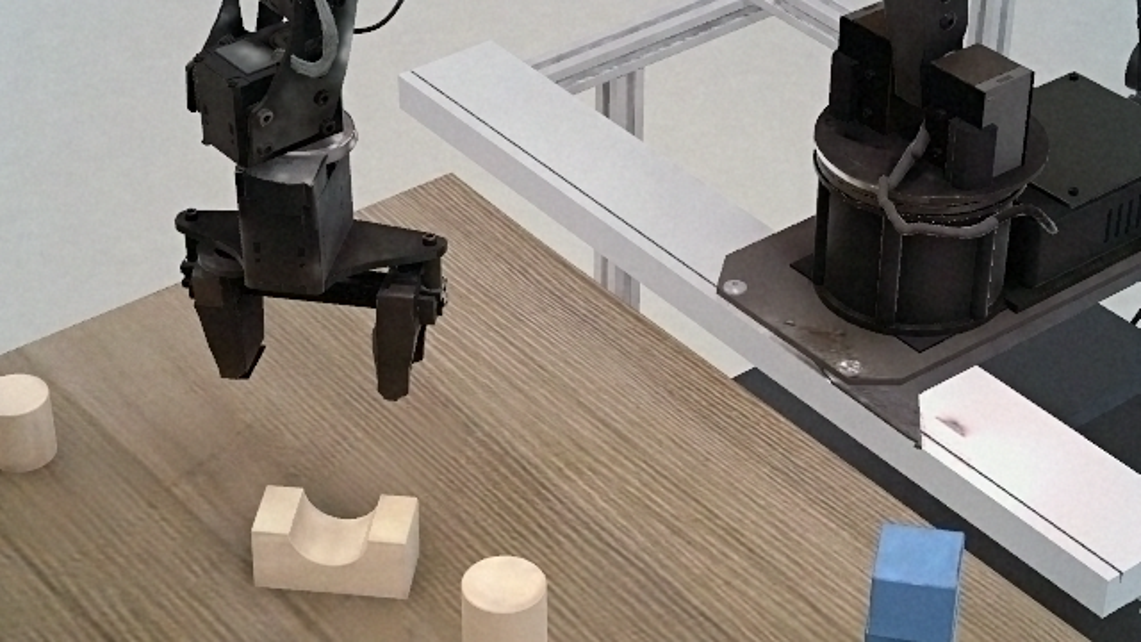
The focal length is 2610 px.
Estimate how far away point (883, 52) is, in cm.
113.6
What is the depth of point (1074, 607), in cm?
162.5
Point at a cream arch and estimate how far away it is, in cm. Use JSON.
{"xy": [323, 555], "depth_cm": 102.5}
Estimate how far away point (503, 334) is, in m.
1.17
